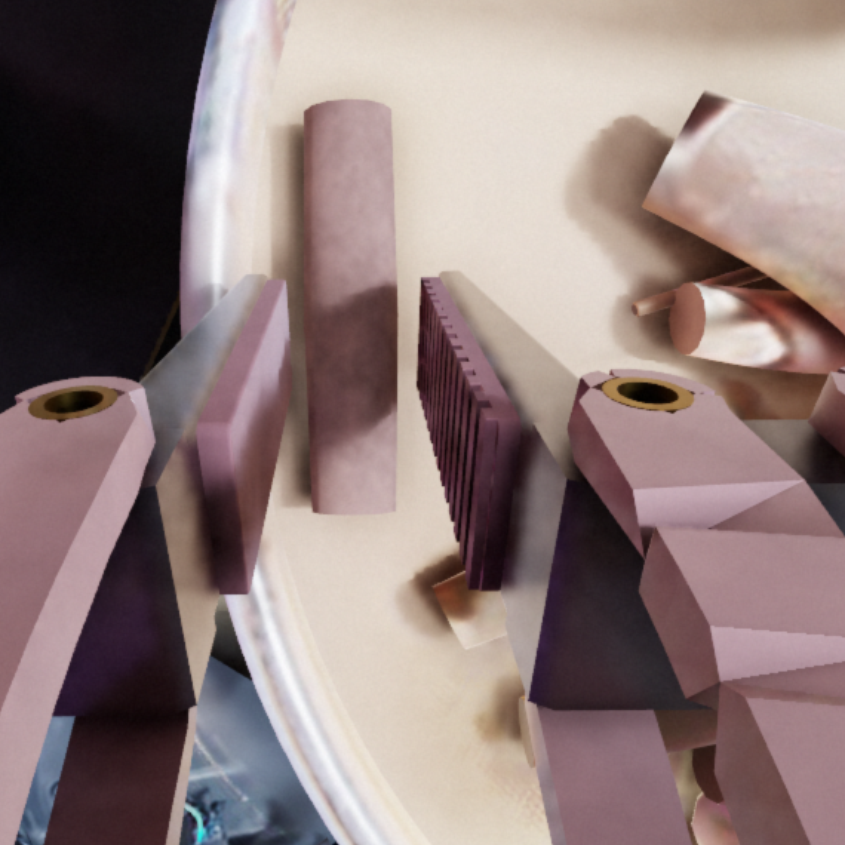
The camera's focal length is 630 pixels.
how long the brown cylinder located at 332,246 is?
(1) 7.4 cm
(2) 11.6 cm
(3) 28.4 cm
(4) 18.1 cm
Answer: 1
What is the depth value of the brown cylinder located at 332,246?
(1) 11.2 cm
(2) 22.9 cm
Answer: 1
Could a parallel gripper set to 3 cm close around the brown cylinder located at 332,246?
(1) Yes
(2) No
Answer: 1
